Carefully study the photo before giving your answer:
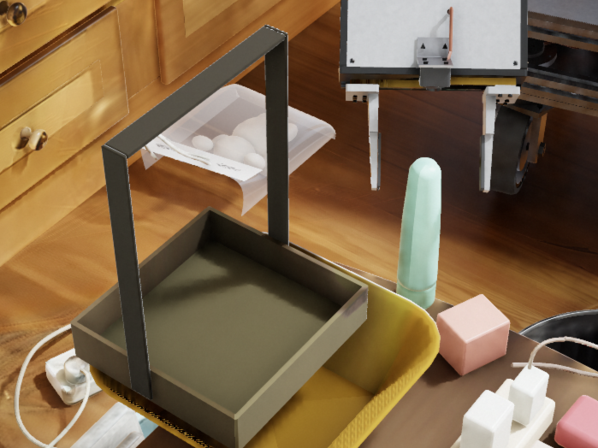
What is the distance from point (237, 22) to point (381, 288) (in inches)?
44.34

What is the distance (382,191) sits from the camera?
2.027 meters

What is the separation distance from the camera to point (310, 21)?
2.370 m

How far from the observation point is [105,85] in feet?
6.294

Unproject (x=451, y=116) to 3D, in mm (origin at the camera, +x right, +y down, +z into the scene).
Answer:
(248, -175, 2168)

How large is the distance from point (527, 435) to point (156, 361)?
29.5 cm

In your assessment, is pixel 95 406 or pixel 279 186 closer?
pixel 279 186

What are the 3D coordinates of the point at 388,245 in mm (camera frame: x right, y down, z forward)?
(131, 32, 1936)

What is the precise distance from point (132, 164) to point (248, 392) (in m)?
1.117

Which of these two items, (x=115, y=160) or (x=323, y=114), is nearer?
(x=115, y=160)

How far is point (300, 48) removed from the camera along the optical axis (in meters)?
2.317

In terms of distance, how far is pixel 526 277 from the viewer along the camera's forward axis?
188.6 centimetres

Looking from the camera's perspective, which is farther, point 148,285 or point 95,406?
point 95,406

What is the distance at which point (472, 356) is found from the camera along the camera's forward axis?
111.2cm

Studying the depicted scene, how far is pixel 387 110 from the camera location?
2.181m

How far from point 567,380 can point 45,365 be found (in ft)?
2.710

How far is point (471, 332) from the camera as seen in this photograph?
110.2 cm
